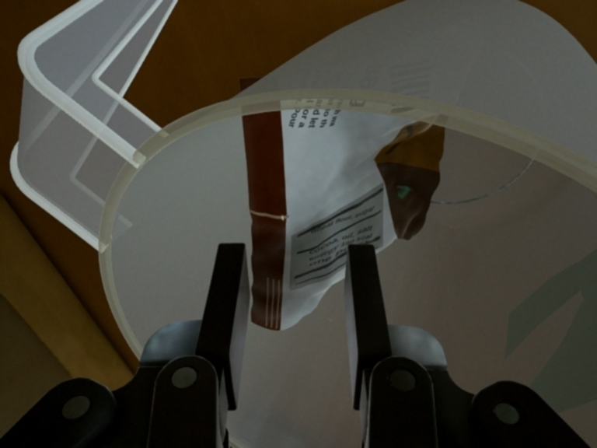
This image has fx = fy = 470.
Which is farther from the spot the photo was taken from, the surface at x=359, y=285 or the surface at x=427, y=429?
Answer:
The surface at x=359, y=285
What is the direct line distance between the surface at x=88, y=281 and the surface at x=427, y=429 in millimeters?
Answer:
Approx. 354 mm
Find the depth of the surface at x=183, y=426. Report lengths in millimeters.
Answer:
Approx. 83 mm
